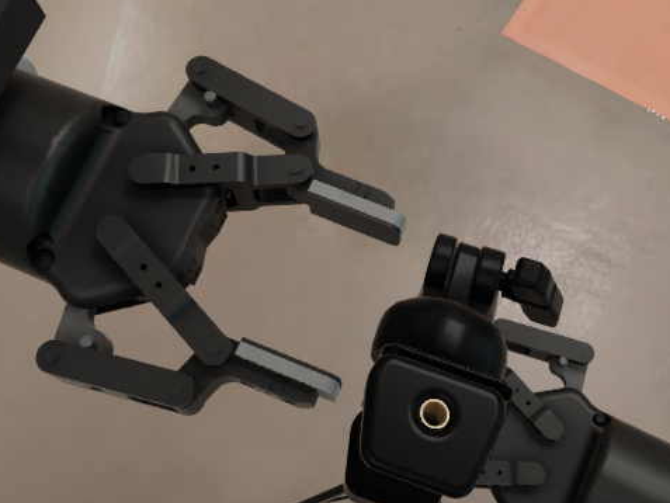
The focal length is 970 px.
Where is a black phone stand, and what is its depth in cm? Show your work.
Position in the image: (408, 453)
Edges: (366, 380), (487, 459)
Span in pixels = √((487 − 366)² + (459 − 380)²) = 145 px
Real span ≈ 3.5 cm
Distance from the camera = focal length × real span / span in pixels = 970 × 3.5 / 145 = 23.4 cm
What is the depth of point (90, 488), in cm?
114.0
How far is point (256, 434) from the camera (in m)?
1.151
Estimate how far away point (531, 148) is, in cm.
127.5
